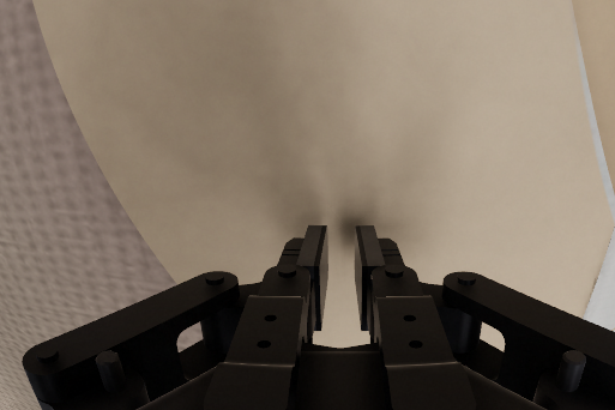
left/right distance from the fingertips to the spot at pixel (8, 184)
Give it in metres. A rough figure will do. Close to 0.16 m to the left.
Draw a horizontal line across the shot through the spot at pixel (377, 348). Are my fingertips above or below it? The fingertips appear above the spot at pixel (377, 348) in the shot.
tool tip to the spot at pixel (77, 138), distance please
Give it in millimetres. About 116 mm.
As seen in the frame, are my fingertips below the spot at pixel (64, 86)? Yes.
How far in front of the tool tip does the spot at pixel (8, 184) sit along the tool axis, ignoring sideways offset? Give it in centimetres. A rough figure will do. 2 cm forward.
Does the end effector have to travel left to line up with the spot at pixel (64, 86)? Yes.
